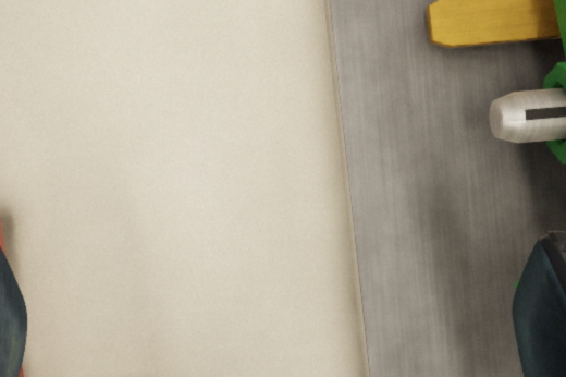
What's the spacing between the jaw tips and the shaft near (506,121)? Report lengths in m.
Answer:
0.078 meters.
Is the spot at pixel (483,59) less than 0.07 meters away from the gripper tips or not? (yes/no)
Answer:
No.
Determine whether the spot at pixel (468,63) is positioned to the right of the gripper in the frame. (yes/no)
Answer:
Yes.
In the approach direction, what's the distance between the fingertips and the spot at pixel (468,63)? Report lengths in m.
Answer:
0.096 meters.
